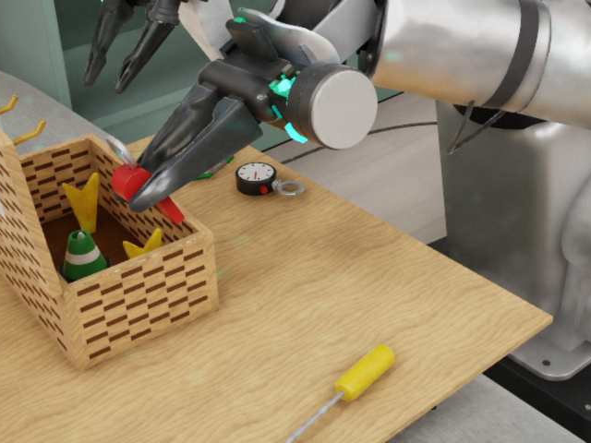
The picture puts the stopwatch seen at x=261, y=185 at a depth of 72.3 cm.
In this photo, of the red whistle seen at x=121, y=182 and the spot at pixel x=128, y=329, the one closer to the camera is the red whistle seen at x=121, y=182.
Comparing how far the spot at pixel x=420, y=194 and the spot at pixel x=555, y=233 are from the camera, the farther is the spot at pixel x=420, y=194.
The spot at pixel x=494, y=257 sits 89.3 cm from the camera.
